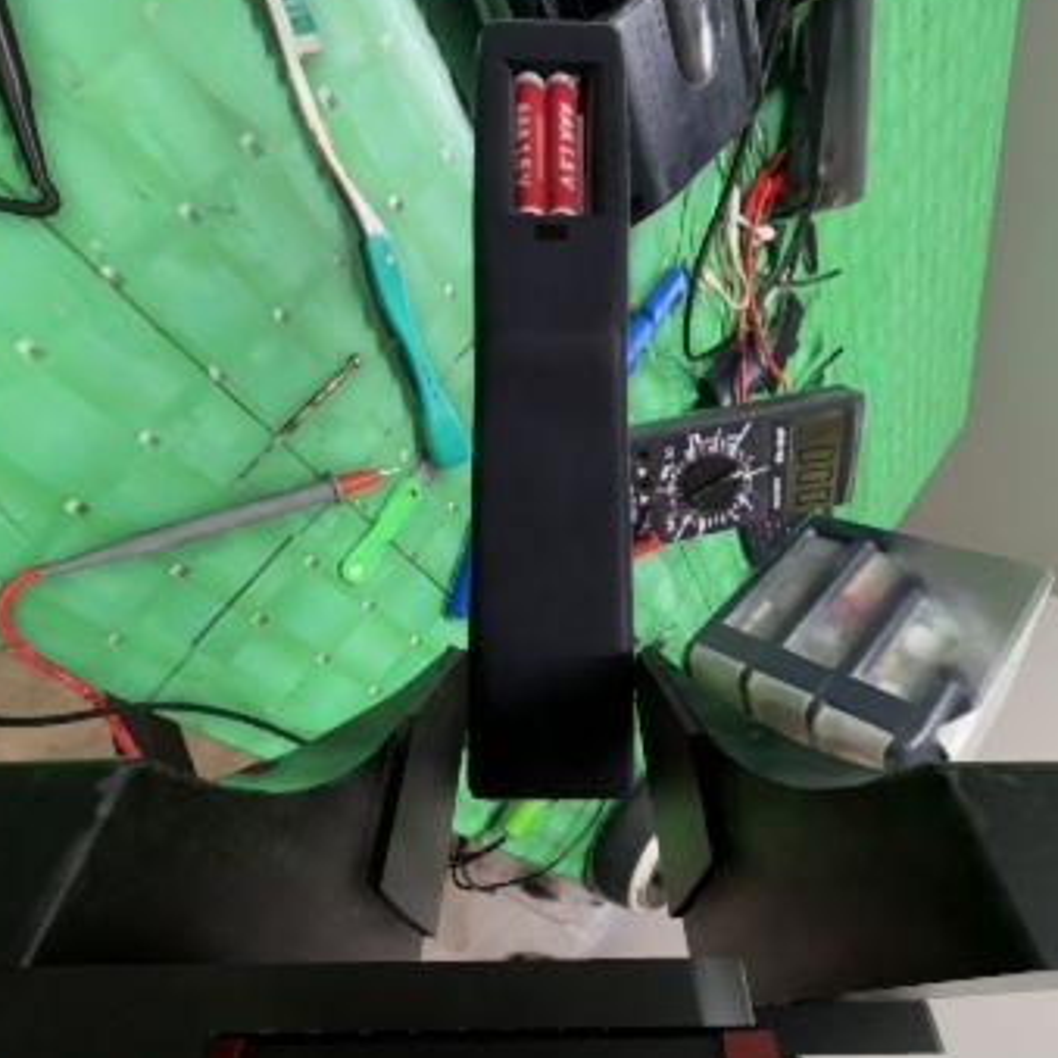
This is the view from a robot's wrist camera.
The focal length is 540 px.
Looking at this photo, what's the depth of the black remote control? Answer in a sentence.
That's 14.8 cm.
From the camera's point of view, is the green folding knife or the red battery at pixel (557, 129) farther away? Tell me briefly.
The green folding knife, I'd say.
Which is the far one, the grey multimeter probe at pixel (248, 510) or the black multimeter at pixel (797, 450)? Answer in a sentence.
The black multimeter is further.
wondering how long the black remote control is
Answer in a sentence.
It measures roughly 21.7 cm.
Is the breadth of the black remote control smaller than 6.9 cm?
Yep.
